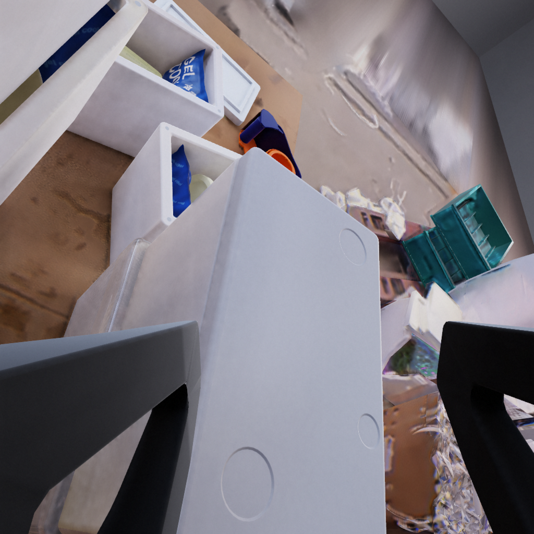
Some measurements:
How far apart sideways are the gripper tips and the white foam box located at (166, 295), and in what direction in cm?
8.4 left
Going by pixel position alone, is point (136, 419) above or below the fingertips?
Below
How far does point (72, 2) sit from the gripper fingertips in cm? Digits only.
23.8
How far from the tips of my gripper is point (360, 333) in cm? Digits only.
24.4
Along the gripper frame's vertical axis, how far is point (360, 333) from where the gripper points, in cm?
10.0 down
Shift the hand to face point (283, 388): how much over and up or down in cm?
0.1 left, then 10.1 down
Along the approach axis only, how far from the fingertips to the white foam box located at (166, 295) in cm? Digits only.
22.7
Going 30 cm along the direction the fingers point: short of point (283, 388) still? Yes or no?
No
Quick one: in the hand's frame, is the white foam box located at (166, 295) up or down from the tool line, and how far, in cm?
7.5 down
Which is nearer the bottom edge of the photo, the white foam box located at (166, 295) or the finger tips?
The finger tips
